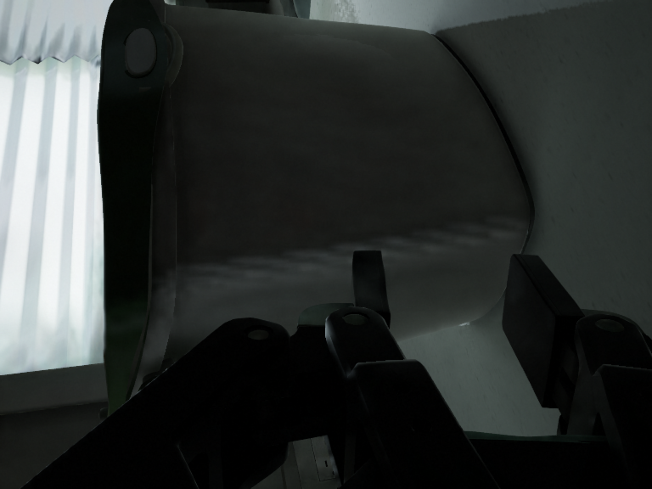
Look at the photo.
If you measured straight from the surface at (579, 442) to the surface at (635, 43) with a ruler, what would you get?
roughly 21.6 centimeters
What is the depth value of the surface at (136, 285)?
roughly 27.0 centimeters
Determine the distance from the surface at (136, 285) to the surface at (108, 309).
roughly 1.5 centimeters
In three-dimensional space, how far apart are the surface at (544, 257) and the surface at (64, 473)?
roughly 30.2 centimeters
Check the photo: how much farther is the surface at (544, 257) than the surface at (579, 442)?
roughly 24.9 centimeters
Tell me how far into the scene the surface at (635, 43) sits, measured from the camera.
roughly 26.2 centimeters
